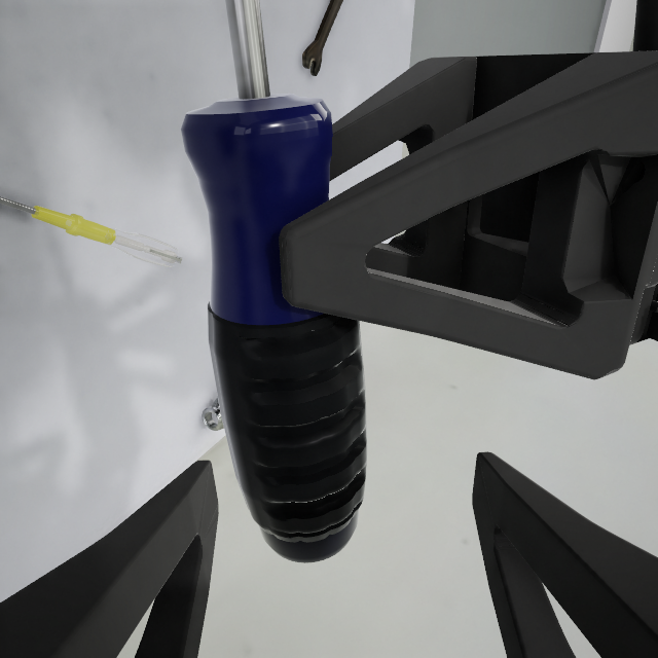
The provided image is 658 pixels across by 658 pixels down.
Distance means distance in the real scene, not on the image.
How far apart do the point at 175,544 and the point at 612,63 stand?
0.116 m

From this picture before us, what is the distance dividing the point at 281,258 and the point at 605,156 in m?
0.065

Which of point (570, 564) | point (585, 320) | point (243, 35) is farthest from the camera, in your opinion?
point (585, 320)

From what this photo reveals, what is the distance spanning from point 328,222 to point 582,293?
5.9 centimetres

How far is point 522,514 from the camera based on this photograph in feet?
0.276

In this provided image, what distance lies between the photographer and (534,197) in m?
0.163

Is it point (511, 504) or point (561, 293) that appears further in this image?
point (561, 293)

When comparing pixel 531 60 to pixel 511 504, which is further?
pixel 531 60

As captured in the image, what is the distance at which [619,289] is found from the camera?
11.4 cm

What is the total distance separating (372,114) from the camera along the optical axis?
0.131 m

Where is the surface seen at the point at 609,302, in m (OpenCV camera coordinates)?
(0.059, -0.005, 0.112)

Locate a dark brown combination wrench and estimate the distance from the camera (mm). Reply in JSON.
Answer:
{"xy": [311, 56], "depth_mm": 440}

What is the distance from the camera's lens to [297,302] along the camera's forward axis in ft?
0.323

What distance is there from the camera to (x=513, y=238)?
174mm

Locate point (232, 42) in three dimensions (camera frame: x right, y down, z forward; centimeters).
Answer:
(-1.7, -5.0, 9.4)

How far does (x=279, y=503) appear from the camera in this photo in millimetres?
126

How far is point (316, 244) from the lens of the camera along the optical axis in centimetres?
9.5

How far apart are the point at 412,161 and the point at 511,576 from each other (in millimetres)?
76
